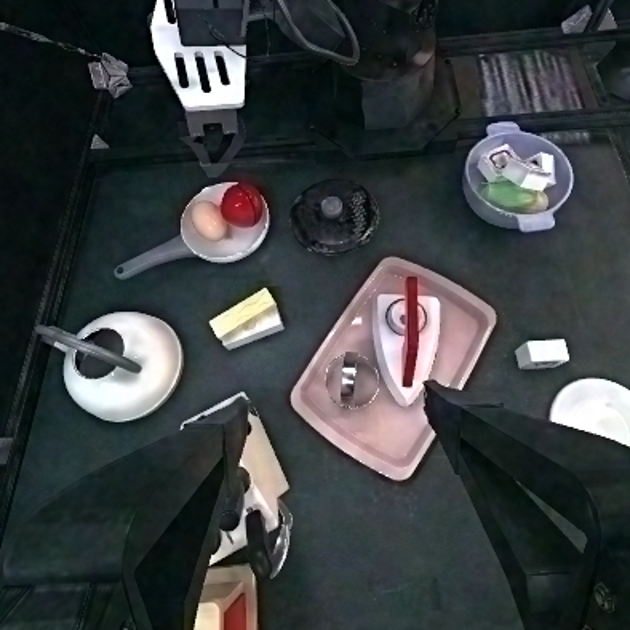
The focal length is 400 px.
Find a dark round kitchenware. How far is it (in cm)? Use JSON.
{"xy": [333, 202], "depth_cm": 49.7}
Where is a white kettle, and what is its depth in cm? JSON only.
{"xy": [136, 365], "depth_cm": 38.4}
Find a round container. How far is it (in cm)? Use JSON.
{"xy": [502, 130], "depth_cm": 48.4}
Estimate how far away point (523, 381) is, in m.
0.424
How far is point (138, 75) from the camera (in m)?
0.637
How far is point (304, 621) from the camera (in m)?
0.361
